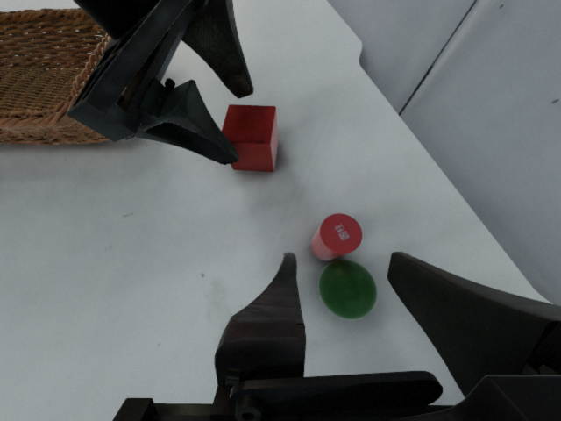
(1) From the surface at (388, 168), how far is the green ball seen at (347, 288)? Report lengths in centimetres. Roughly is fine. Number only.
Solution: 15
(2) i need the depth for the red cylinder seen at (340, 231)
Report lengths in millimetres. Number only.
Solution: 125
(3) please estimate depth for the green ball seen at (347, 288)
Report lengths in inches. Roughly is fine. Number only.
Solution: 5
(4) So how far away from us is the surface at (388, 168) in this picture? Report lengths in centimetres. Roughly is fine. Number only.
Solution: 21
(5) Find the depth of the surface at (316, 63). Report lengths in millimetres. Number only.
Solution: 281
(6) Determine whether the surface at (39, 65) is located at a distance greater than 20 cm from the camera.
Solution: yes
